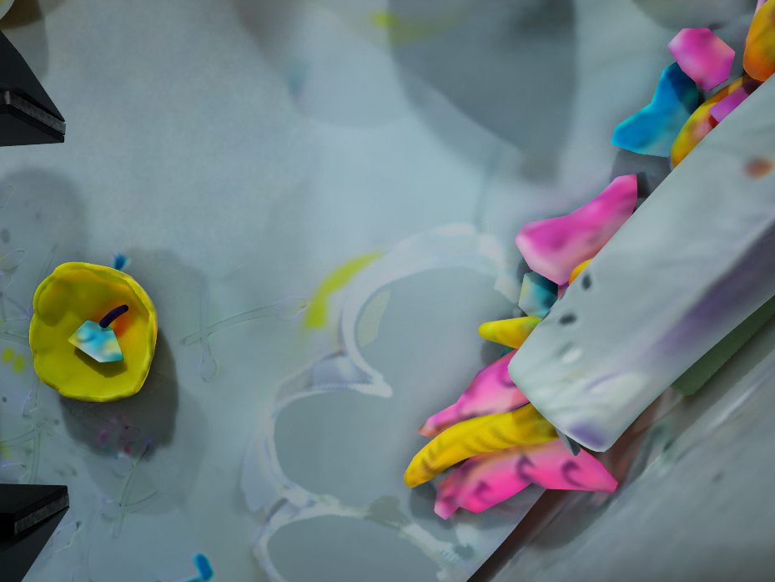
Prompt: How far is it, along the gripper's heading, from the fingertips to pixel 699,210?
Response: Still 3.7 centimeters.

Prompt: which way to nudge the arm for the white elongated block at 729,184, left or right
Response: The answer is right.

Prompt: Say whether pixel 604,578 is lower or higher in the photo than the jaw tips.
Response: In the photo, pixel 604,578 appears lower than the jaw tips.

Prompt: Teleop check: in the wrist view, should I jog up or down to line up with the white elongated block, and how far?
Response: I'd say 3.7 centimeters up.

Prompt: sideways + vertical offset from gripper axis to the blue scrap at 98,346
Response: You'd move 3.7 centimeters left and 1.5 centimeters down.

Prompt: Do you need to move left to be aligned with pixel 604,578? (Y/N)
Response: N

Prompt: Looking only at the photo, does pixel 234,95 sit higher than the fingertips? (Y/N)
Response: Y.

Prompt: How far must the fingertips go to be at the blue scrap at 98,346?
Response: My estimate: 10.6 centimeters.

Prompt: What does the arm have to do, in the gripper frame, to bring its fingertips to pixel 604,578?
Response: Go 15.0 centimeters right, 7.4 centimeters down and 2.3 centimeters forward.

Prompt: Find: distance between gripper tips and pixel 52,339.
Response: Around 11.7 centimeters to pixel 52,339.

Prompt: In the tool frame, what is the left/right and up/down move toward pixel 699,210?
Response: The alignment correction needed for pixel 699,210 in gripper coordinates is 18.1 centimeters right and 3.1 centimeters up.

